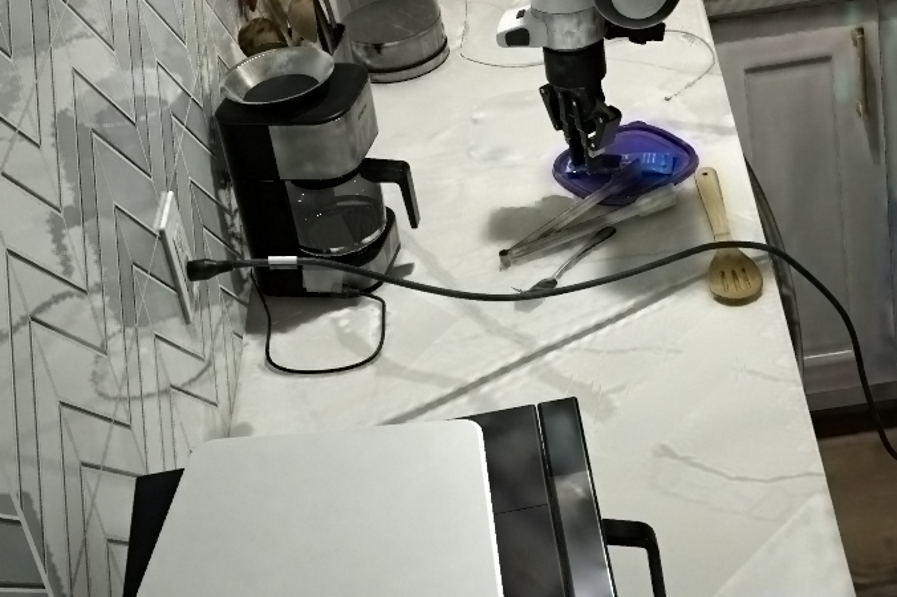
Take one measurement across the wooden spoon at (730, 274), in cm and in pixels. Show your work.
Real size ~ 6.3 cm
Edges: (707, 274), (761, 274)
Apparent size = 761 - 707 = 54 px
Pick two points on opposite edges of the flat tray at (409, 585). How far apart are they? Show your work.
Real size ~ 26.3 cm
Edges: (142, 578), (494, 532)
Apparent size = sqrt((494 - 142)**2 + (578 - 532)**2) = 355 px
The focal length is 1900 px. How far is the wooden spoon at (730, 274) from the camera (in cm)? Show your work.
Depth = focal length * real size / apparent size = 1900 * 6.3 / 54 = 221.7 cm
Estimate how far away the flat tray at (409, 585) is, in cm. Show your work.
Depth = focal length * real size / apparent size = 1900 * 26.3 / 355 = 140.8 cm
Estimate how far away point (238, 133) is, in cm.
221.7
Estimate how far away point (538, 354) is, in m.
2.163
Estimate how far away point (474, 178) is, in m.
2.515
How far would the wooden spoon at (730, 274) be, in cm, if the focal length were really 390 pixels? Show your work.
Depth = focal length * real size / apparent size = 390 * 6.3 / 54 = 45.5 cm
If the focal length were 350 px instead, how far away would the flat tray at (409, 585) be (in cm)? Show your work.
Depth = focal length * real size / apparent size = 350 * 26.3 / 355 = 25.9 cm
